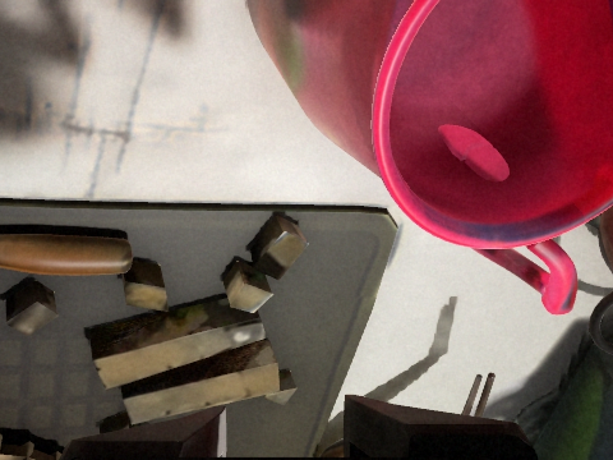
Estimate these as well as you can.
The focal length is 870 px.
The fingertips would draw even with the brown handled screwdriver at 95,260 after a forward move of twelve centimetres.
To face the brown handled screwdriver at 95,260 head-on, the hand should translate seven centimetres left and one centimetre up.
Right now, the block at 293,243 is fourteen centimetres from the gripper tips.
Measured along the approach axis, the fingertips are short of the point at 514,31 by twelve centimetres.
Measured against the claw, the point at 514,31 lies right.
